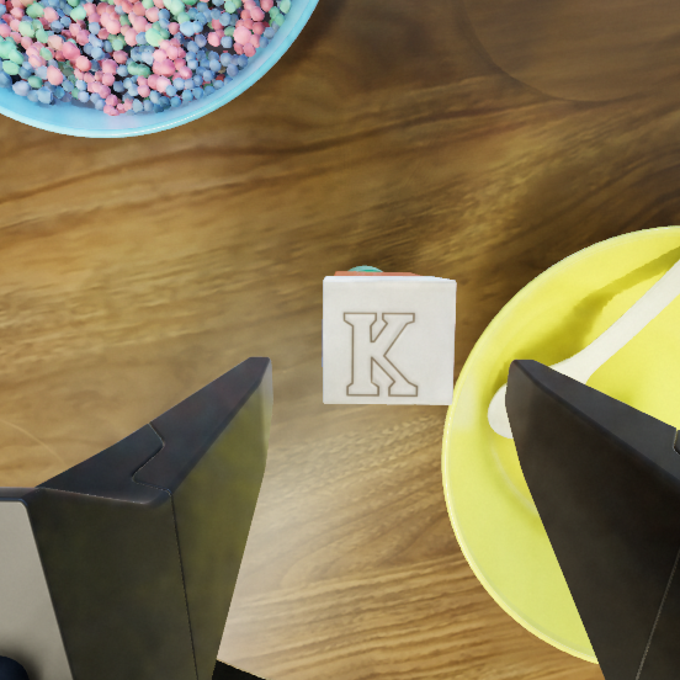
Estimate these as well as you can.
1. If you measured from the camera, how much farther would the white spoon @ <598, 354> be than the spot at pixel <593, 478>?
I'd say 159 mm.
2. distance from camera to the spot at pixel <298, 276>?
Depth: 276 mm.
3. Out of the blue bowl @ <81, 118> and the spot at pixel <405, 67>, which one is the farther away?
The spot at pixel <405, 67> is deeper.
